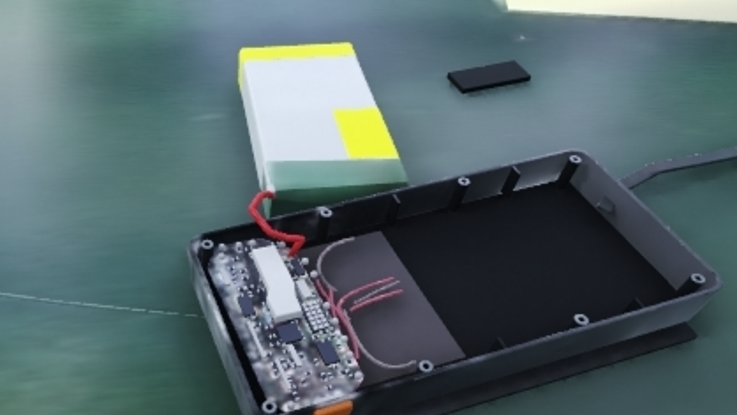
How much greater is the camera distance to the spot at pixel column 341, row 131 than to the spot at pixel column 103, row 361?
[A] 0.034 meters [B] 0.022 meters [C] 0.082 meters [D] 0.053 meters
C
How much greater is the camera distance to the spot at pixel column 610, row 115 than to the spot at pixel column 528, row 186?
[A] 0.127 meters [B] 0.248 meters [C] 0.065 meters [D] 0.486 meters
C
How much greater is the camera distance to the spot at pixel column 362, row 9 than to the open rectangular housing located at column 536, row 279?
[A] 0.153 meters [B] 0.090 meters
A
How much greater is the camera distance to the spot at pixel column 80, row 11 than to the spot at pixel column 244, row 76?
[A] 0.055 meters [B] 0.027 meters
A
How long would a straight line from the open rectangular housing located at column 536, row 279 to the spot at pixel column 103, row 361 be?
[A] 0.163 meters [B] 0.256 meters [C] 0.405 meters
A
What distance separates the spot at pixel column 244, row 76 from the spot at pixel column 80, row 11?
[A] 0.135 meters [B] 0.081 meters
A
